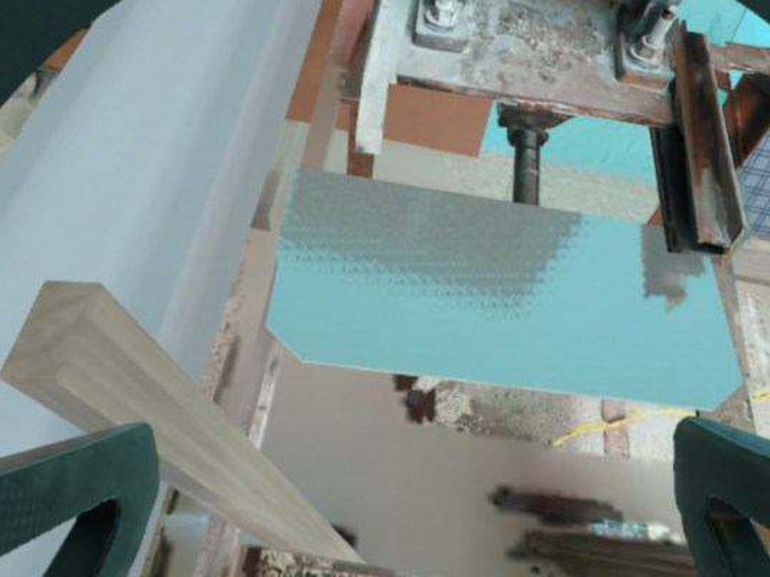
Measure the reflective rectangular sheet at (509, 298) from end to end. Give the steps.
Real span ≈ 36.9 cm
Edges: (277, 260), (730, 335)
Span in pixels = √((730 - 277)² + (335 - 260)²) = 459 px
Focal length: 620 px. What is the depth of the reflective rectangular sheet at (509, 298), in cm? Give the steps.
Distance from the camera = focal length × real span / span in pixels = 620 × 36.9 / 459 = 49.8 cm
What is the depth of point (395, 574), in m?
0.386
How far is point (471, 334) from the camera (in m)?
0.462
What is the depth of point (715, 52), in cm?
63.4
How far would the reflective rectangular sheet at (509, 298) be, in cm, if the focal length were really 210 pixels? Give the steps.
Distance from the camera = focal length × real span / span in pixels = 210 × 36.9 / 459 = 16.9 cm
